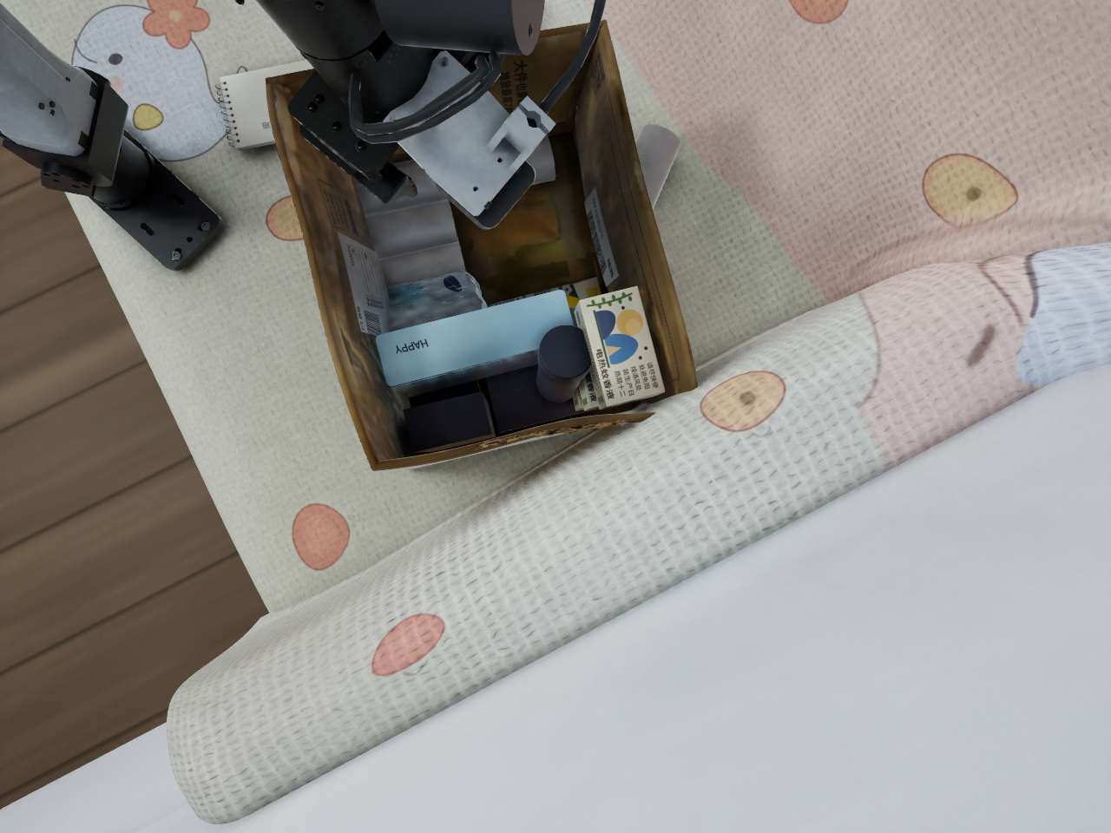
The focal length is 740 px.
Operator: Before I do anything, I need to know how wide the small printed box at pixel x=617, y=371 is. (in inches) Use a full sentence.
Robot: The true width of the small printed box at pixel x=617, y=371 is 1.9 inches.
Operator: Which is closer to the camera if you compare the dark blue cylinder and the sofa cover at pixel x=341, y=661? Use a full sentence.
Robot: Of the dark blue cylinder and the sofa cover at pixel x=341, y=661, the camera is closer to the sofa cover.
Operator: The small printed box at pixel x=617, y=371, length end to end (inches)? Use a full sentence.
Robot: The actual length of the small printed box at pixel x=617, y=371 is close to 3.3 inches.
